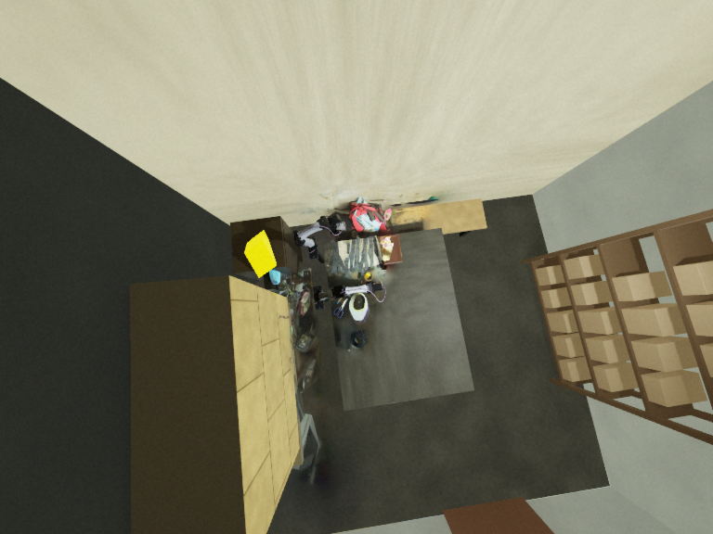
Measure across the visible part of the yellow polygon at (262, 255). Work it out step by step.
Physical size ≈ 31.5 cm
Opposite edges: (252, 238), (270, 269)
Apparent size = sqrt((270 - 252)^2 + (269 - 238)^2) = 36 px
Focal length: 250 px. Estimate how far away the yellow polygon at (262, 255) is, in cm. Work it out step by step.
Distance from the camera = focal length * physical size / apparent size = 250 * 31.5 / 36 = 218.8 cm
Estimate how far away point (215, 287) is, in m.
1.354
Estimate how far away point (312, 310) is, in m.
2.770
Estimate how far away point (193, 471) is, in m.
1.216
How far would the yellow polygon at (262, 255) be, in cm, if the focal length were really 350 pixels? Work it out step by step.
Distance from the camera = focal length * physical size / apparent size = 350 * 31.5 / 36 = 306.2 cm
